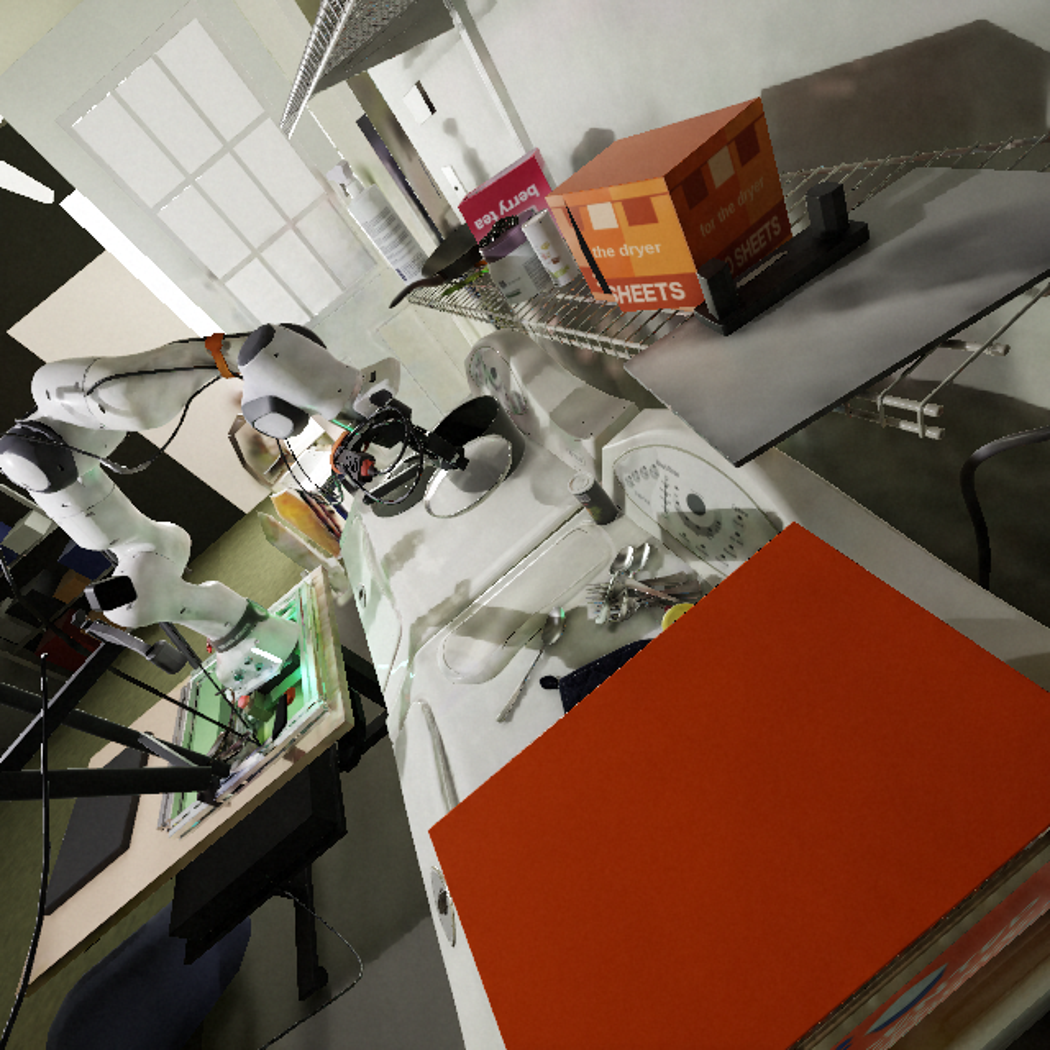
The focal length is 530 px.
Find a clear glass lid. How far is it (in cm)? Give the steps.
Location: (451, 489)
Endpoints: (425, 510), (510, 442)
Size in pixels = sqrt((510 - 425)^2 + (510 - 442)^2) = 109 px
True size: about 19.1 cm
Depth = focal length * true size / size in pixels = 530 * 19.1 / 109 = 92.9 cm
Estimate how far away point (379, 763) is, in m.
2.006
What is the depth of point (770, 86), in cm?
59.0
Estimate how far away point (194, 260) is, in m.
2.003
